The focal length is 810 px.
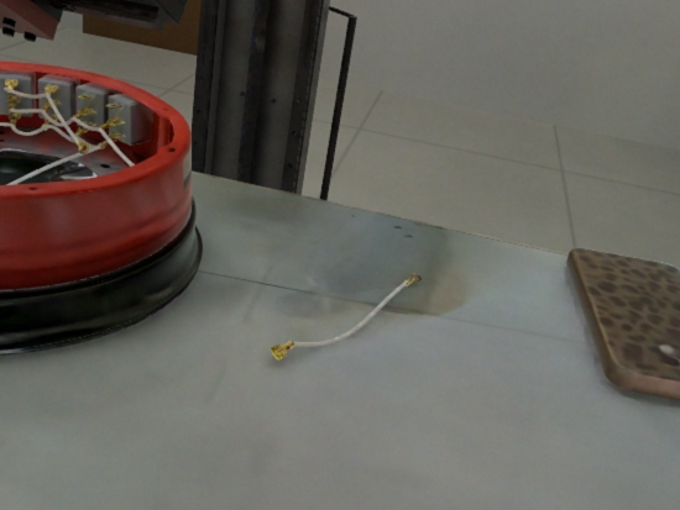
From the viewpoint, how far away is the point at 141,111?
0.496m

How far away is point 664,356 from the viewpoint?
0.435 metres

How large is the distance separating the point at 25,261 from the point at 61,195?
0.034m

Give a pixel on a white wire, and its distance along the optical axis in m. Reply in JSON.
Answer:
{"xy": [280, 353], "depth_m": 0.390}

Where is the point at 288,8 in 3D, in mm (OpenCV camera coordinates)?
(-59, -281, 930)

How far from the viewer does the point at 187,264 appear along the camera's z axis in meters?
0.449

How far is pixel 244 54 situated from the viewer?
3.163 ft

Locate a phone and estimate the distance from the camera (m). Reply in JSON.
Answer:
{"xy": [673, 338], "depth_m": 0.454}

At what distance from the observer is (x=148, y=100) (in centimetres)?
48.7

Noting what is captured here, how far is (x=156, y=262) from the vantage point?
408 millimetres

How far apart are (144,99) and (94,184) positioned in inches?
5.28

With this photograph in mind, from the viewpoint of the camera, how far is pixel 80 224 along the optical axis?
365 mm

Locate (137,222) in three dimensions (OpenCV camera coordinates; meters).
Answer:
(-0.098, -0.016, 0.391)

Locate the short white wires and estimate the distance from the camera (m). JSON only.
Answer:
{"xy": [45, 109], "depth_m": 0.496}

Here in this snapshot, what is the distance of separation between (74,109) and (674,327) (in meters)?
0.388

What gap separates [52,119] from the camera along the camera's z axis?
49.4 cm

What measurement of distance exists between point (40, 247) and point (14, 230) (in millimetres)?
14

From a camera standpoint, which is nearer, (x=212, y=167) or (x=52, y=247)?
(x=52, y=247)

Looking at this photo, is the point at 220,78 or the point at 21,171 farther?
the point at 220,78

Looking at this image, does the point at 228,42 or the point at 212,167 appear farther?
the point at 212,167
